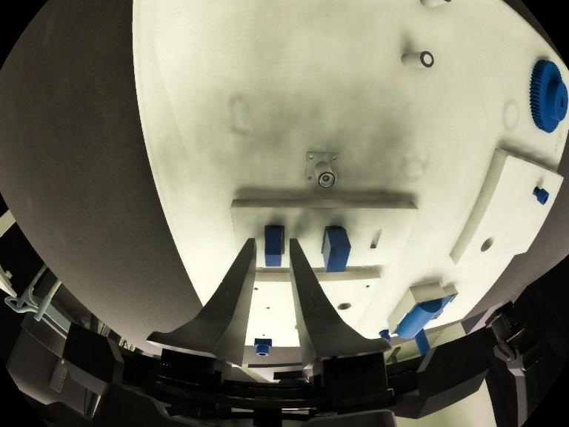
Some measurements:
Estimate the camera's range to point x=469, y=147.
1. 0.103 m
2. 0.193 m
Answer: 1.
Can you measure the large blue cylinder near x=408, y=322 to the small blue upright block near x=274, y=247?
1. 0.289 m
2. 0.171 m
Answer: 2.
Let me know whether the small blue upright block near x=274, y=247 is farther from the camera than 0.06 m.
1. No
2. Yes
Answer: 2.
Please give distance of point x=469, y=147 from point x=477, y=90.
1. 0.039 m
2. 0.079 m
Answer: 1.
